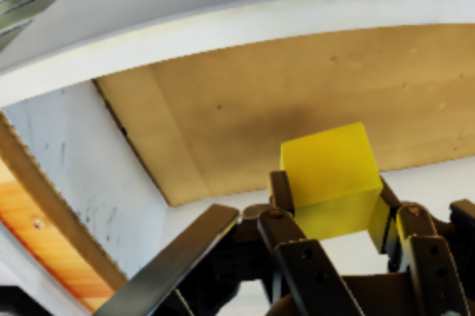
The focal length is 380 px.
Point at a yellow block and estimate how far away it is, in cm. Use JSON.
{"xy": [316, 171], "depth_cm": 15.4}
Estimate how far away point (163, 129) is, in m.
0.21
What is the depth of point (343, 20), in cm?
9.1
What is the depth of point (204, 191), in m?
0.27
